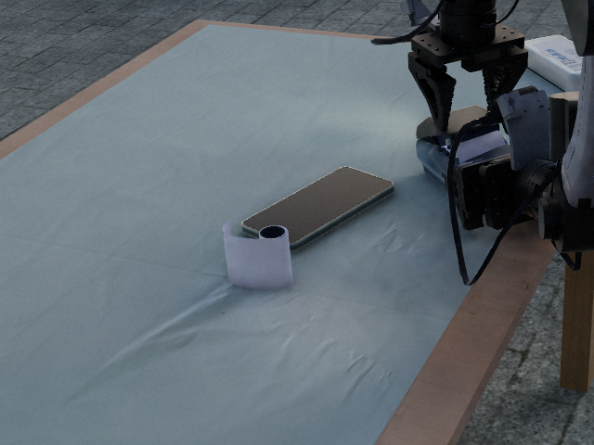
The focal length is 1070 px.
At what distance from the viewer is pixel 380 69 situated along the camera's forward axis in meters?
1.515

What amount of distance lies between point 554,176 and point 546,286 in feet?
3.464

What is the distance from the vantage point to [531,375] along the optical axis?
1713 millimetres

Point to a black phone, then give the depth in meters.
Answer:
[310, 207], 1.147 meters

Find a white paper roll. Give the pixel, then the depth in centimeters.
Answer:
(264, 265), 101.9 centimeters

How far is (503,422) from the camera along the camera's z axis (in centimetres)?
161.9

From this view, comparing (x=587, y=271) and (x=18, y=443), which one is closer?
(x=18, y=443)

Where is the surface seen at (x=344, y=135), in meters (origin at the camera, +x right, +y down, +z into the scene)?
(0.059, -0.107, 1.328)

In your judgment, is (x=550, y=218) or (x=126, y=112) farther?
(x=126, y=112)

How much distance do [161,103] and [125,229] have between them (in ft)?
1.167

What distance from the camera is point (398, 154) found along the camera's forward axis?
1270 millimetres

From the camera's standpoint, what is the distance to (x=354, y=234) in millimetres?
1112

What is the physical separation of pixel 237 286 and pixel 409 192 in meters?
0.251

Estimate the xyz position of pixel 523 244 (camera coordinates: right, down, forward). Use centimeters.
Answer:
(22.6, 2.2, 106.7)

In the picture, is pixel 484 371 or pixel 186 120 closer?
pixel 484 371

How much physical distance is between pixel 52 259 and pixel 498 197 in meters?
0.461

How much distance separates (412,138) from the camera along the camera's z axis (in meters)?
1.305

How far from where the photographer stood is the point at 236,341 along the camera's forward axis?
95.9 centimetres

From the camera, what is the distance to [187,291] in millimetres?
1039
